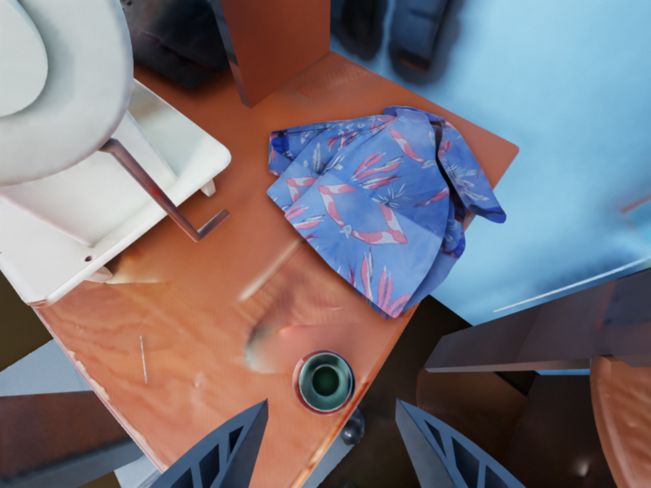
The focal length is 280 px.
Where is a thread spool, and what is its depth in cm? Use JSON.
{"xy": [332, 389], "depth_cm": 12.4}
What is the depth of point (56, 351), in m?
0.84
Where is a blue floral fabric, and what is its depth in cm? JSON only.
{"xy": [370, 227], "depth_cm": 26.5}
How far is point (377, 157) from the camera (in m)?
0.30
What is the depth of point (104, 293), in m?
0.25
